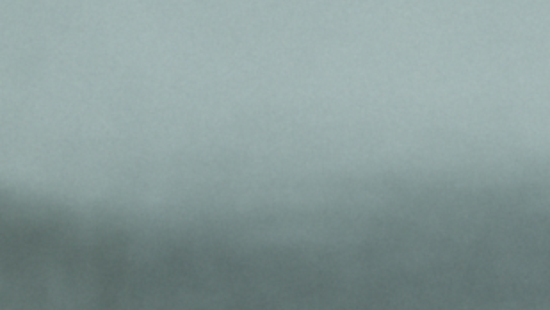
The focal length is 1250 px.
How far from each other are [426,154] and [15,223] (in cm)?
3.9

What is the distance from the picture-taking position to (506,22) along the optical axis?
110 mm

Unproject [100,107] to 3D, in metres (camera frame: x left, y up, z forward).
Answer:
(0.016, 0.004, 0.114)

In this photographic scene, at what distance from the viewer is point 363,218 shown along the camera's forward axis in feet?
0.39

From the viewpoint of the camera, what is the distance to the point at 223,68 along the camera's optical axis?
112 mm

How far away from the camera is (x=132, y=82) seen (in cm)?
11.3

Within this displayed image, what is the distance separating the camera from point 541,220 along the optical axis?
0.385 feet

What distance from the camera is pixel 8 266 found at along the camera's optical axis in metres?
0.12

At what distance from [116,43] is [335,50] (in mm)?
20

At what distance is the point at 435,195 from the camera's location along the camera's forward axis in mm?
116

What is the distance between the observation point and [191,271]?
0.394ft

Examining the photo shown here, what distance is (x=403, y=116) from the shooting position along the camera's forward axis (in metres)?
0.11

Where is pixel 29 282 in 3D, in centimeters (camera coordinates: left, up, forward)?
(2.4, -1.2, 12.2)

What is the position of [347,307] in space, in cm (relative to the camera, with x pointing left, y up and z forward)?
(-0.7, -1.5, 12.1)
